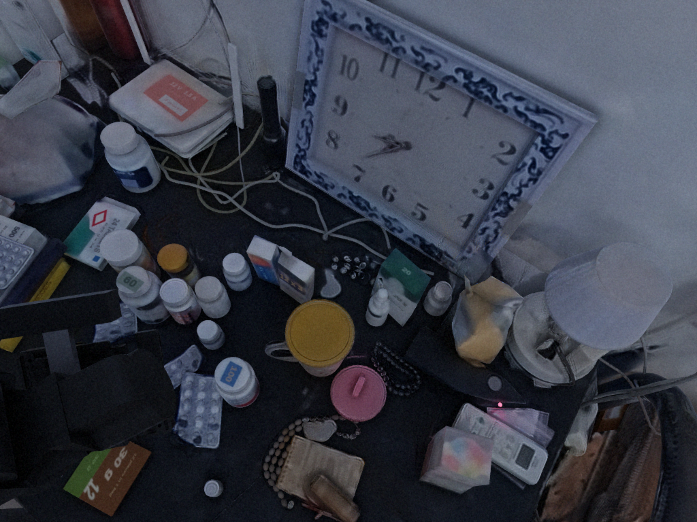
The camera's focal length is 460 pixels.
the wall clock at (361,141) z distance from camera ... 69.7 centimetres.
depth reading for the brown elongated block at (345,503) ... 56.6 centimetres.
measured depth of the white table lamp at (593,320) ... 51.1 centimetres.
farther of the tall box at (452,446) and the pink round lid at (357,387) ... The pink round lid.
